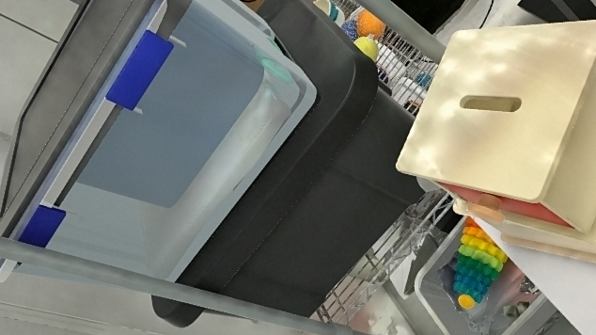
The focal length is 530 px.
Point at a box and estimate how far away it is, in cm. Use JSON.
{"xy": [518, 111], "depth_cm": 46.7}
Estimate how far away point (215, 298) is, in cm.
84.2
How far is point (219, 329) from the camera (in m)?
1.782
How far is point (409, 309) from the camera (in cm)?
179.4
